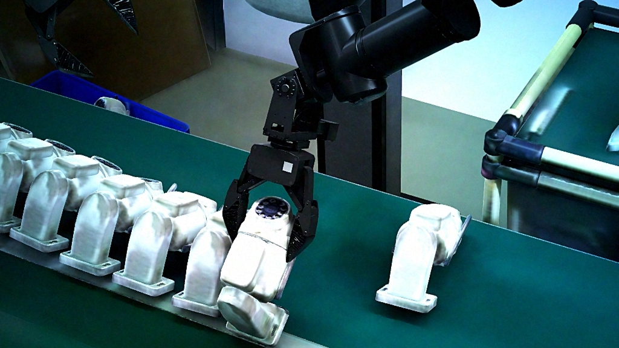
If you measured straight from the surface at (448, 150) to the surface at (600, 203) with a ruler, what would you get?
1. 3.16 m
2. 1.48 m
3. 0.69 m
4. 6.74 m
2
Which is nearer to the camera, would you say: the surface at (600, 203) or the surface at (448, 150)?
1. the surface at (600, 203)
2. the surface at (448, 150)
1
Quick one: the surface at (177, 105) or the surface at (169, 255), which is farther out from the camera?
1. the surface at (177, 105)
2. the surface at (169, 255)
1
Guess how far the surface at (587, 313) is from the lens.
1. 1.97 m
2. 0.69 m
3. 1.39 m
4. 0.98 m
1
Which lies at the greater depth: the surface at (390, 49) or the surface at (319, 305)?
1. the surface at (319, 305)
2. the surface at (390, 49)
1
